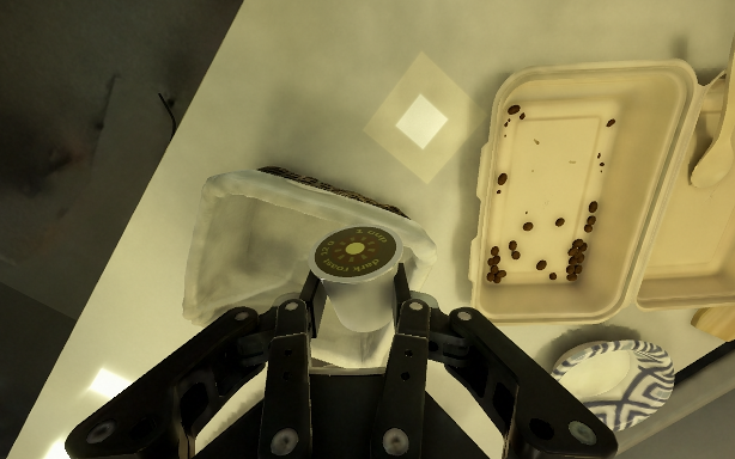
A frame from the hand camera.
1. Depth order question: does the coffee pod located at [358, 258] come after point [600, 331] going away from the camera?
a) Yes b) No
b)
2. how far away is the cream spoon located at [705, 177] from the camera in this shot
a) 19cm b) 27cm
b)
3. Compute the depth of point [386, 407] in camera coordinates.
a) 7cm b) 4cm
a)
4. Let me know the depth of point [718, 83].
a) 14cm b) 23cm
b)
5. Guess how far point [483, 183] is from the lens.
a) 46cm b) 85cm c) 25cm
c)
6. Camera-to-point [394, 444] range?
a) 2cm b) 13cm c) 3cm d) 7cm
d)
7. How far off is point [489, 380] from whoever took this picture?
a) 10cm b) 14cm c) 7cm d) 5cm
a)
